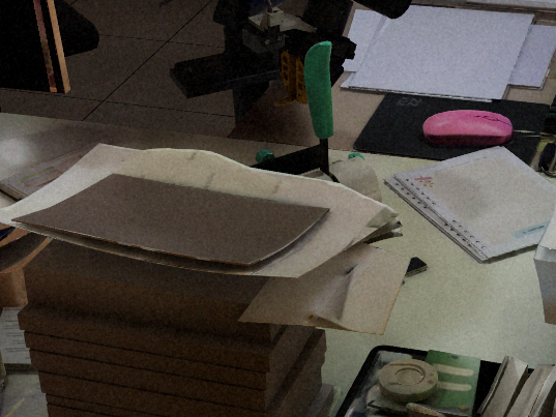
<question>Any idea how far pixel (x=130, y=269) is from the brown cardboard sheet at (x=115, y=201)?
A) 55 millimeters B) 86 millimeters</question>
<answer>B)</answer>
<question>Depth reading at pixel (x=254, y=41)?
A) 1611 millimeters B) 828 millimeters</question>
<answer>A)</answer>
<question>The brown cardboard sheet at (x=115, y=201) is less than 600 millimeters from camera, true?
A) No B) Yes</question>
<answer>A)</answer>
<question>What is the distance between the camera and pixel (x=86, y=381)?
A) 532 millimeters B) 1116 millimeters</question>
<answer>B)</answer>
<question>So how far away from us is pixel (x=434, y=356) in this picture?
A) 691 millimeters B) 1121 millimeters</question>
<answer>B)</answer>
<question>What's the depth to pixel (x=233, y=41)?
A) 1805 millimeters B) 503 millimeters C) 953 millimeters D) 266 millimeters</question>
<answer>A)</answer>
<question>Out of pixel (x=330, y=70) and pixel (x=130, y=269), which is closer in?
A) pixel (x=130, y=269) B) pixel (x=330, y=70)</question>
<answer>A)</answer>
